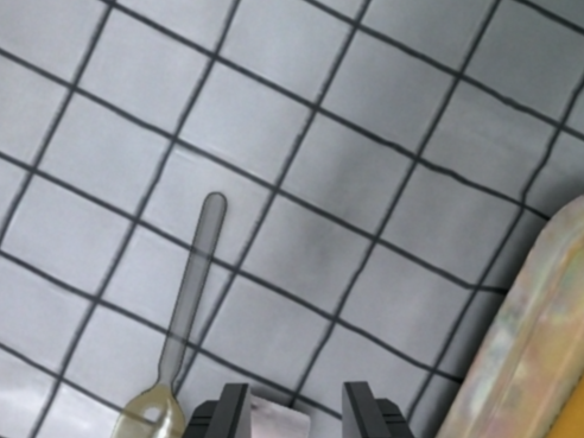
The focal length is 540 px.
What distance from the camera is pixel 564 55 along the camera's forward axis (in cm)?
22.2

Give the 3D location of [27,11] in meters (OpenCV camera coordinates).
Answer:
(-0.108, -0.085, 0.222)

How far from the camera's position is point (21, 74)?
0.22m

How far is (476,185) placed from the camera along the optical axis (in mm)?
227

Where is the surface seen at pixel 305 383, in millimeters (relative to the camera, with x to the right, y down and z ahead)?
(6, 72, 234)

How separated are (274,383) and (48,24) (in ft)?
0.59

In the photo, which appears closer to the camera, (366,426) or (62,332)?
(366,426)

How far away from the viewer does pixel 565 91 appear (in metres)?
0.22

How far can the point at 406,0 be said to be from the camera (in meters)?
0.22

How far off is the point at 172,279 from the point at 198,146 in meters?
0.06

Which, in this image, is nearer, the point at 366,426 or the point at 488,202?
the point at 366,426

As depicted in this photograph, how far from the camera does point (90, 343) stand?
230mm

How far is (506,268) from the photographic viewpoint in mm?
230

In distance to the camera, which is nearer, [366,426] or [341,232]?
[366,426]

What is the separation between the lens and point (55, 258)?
229 millimetres

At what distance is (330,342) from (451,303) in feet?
0.18

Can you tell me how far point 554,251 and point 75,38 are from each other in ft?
0.70

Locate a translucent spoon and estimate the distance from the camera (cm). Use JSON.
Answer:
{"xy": [147, 437], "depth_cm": 23.2}
